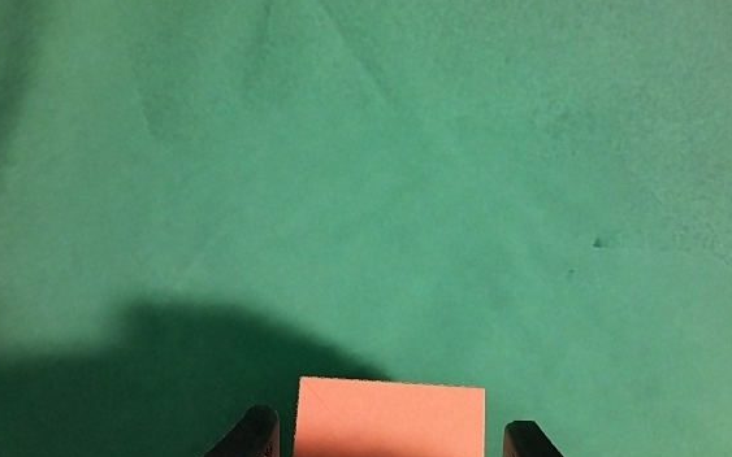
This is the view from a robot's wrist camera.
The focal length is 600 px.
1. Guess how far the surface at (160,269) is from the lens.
The distance from the camera to the surface at (160,269) comes out to 168 millimetres.
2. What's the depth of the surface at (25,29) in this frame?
From where the picture was taken, the surface at (25,29) is about 192 millimetres away.
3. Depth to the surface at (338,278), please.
The surface at (338,278) sits 165 millimetres from the camera.
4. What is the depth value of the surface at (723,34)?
From the viewpoint of this photo, the surface at (723,34) is 181 millimetres away.
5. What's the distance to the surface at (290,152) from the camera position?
From where the picture was taken, the surface at (290,152) is about 177 millimetres away.
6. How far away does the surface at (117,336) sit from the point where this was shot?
The estimated depth of the surface at (117,336) from the camera is 163 millimetres.
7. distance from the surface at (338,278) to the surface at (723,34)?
The distance of the surface at (338,278) from the surface at (723,34) is about 138 millimetres.
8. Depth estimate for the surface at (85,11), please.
The distance from the camera to the surface at (85,11) comes out to 194 millimetres.
